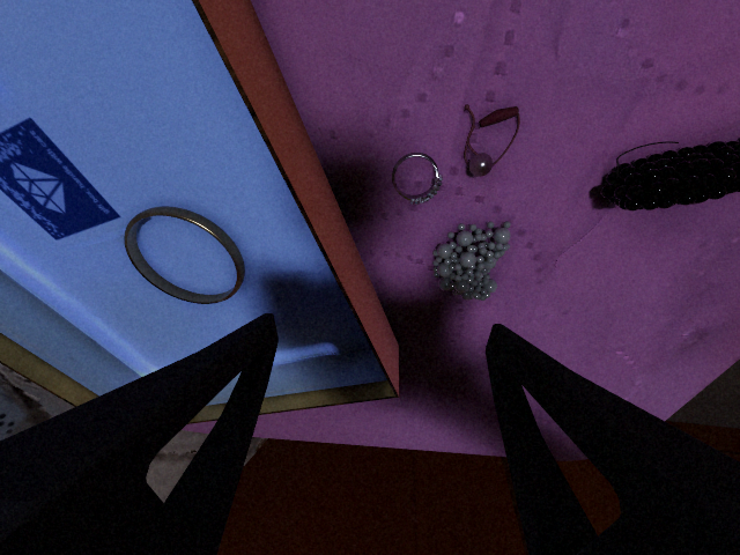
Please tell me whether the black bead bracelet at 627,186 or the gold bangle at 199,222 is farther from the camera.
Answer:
gold bangle
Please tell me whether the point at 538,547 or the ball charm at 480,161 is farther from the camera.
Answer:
ball charm at 480,161
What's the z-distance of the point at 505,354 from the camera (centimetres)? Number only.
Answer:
9.5
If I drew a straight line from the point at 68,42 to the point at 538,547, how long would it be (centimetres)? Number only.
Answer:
23.1
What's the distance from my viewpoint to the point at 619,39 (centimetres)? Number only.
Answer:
10.9
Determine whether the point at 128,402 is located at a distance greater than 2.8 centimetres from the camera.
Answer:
yes
